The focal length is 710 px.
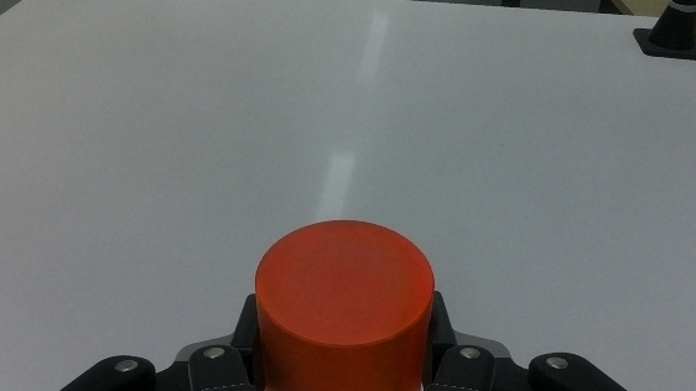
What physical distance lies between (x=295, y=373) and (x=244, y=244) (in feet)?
1.056

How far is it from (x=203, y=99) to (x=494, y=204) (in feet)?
0.972

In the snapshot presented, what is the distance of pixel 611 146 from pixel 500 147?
0.327 ft

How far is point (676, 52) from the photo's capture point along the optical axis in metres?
0.798

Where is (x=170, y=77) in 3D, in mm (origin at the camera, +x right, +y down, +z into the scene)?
(-176, -117, 708)

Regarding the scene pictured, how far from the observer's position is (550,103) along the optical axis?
2.269 feet

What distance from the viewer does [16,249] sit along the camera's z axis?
0.474 m

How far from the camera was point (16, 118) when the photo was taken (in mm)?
626

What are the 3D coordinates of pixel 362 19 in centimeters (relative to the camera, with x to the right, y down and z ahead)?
(1.7, -21.4, 86.6)

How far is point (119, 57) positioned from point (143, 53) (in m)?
0.025

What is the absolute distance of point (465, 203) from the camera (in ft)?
1.772

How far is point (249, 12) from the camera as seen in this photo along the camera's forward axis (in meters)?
0.869

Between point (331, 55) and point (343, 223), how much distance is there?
23.53 inches

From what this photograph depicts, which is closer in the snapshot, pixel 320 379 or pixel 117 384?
pixel 117 384

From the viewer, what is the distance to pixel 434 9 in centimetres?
90.6

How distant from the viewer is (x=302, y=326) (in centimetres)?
16.5

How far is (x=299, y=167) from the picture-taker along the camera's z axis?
1.885 feet

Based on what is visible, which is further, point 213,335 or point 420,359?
point 213,335

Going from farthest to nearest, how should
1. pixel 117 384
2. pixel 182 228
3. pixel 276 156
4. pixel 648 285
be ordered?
pixel 276 156 > pixel 182 228 > pixel 648 285 > pixel 117 384

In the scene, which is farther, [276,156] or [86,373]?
[276,156]

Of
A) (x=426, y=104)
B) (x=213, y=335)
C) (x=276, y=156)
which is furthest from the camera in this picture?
(x=426, y=104)

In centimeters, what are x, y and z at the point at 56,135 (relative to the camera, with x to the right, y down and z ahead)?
(-24.7, -5.1, 60.3)

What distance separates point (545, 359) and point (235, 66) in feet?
2.056
